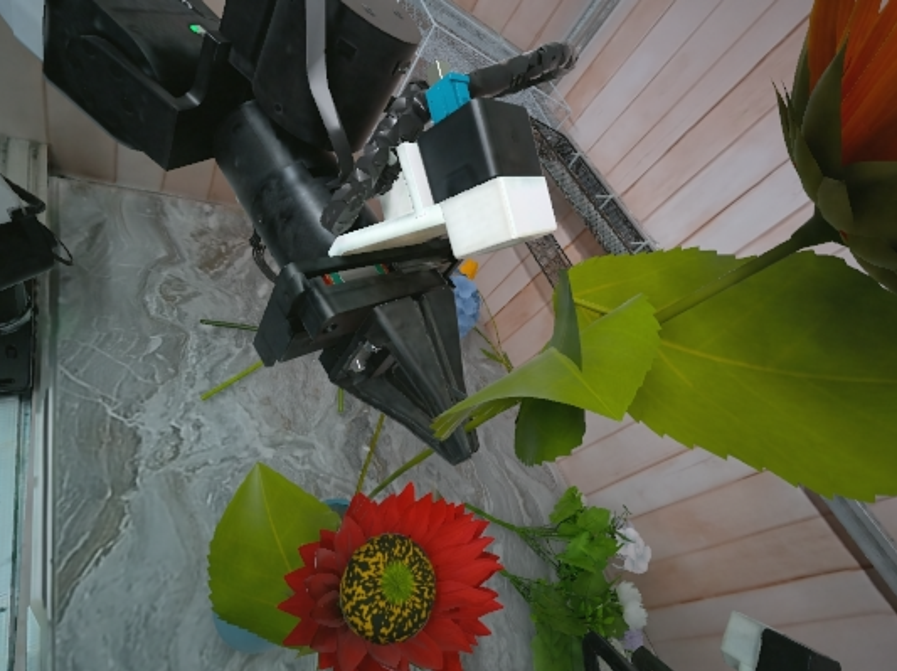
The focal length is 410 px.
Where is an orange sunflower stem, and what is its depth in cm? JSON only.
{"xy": [869, 116], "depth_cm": 6.7}
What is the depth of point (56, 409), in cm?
43.5
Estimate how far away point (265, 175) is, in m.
0.201
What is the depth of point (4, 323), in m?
0.426
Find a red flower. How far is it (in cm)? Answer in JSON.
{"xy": [355, 592], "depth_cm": 17.8}
